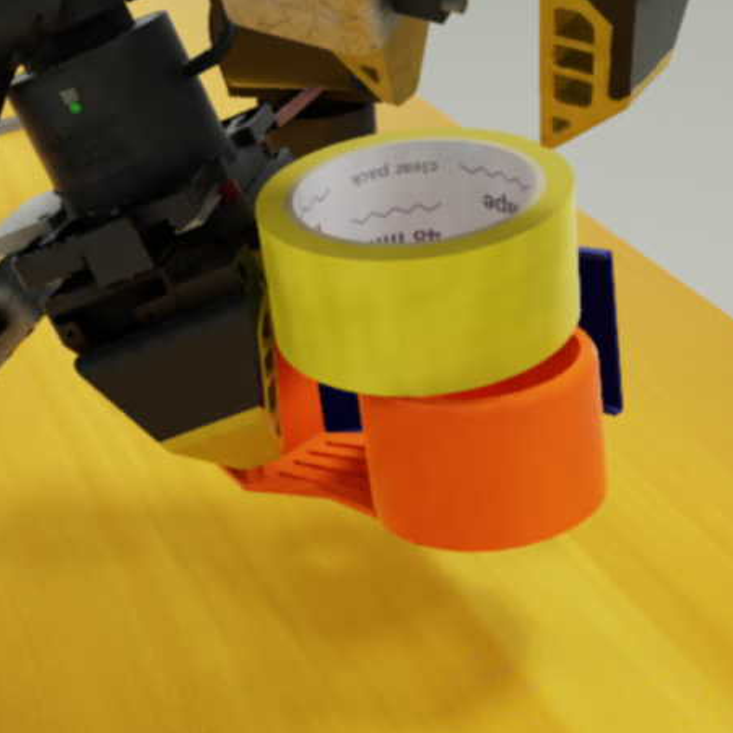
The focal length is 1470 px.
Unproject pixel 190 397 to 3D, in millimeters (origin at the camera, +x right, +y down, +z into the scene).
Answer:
(-54, 9, 454)

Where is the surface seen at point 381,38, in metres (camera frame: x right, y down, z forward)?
(0.003, -0.072, 0.320)

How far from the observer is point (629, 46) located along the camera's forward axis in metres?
0.359

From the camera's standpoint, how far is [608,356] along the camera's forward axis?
0.511 m

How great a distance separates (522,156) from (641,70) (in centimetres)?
9.4

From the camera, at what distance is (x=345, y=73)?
27.74 inches

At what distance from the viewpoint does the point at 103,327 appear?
1.515ft

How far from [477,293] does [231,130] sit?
0.390 feet

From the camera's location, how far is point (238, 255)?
445mm

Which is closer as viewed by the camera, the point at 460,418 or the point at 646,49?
the point at 646,49

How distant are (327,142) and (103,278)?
0.326 meters

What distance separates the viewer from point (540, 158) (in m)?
0.463

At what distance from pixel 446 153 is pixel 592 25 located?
0.131m

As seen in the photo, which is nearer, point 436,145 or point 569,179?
point 569,179

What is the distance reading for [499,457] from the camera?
428 mm

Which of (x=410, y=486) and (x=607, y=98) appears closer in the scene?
(x=607, y=98)

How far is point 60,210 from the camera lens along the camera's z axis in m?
0.468

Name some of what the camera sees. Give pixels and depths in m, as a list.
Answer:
- yellow tape roll (442, 290): 0.416 m
